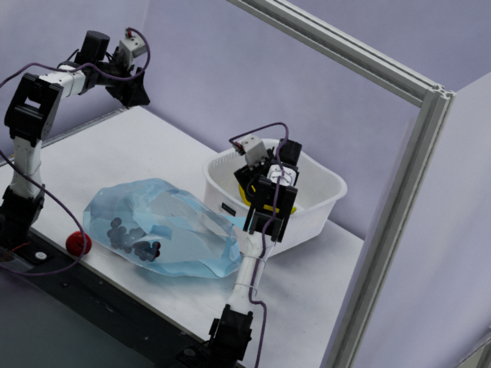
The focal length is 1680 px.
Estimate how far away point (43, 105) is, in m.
3.65
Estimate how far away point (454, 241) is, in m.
3.52
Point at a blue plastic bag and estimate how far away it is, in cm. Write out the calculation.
Location: (156, 213)
Opposite edges: (148, 268), (184, 190)
Size in the image = √((184 − 148)² + (268 − 190)²) = 86 px
Actual size ≈ 20.2 cm
Depth = focal length × actual size / size in the image = 1680 × 20.2 / 86 = 394.6 cm
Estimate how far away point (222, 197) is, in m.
4.09
